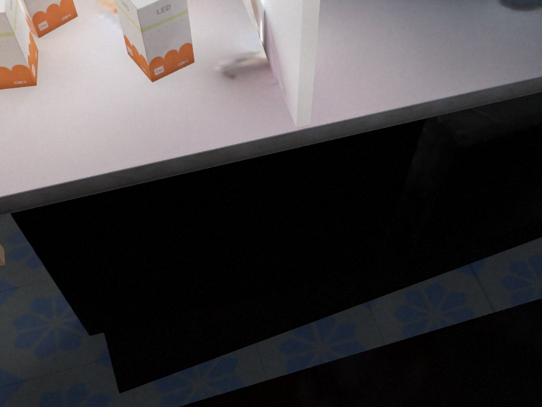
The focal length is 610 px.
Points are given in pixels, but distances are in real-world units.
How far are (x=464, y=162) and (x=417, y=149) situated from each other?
4.46 inches

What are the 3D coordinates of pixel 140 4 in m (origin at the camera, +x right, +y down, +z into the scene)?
(-0.112, -0.171, 0.525)

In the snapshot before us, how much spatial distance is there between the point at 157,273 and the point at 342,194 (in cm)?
34.6

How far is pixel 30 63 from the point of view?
1.897 feet

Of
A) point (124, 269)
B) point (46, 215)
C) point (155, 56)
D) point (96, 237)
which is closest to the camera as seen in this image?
point (155, 56)

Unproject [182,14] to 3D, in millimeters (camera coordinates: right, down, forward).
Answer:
(-80, -172, 556)

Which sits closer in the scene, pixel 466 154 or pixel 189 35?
pixel 189 35

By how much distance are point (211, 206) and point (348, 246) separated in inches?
13.69

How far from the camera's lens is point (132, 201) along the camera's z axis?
34.33 inches

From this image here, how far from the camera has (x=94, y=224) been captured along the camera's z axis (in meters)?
0.893

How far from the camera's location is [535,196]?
48.17 inches

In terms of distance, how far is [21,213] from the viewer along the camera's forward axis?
0.827m

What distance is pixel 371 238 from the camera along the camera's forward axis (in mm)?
1170

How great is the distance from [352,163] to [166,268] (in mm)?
372

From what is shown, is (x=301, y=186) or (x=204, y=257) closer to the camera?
(x=301, y=186)

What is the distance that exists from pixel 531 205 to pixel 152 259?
78.5 cm

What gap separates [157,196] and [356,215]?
1.240ft

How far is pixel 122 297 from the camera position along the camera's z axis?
3.601ft

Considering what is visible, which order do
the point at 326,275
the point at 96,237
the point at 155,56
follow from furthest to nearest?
the point at 326,275 → the point at 96,237 → the point at 155,56

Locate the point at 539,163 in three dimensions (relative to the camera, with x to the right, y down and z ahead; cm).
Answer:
(49.2, -7.3, 110.1)

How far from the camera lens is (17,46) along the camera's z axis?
54.8 centimetres

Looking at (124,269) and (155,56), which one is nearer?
(155,56)

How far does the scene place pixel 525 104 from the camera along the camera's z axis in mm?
1002
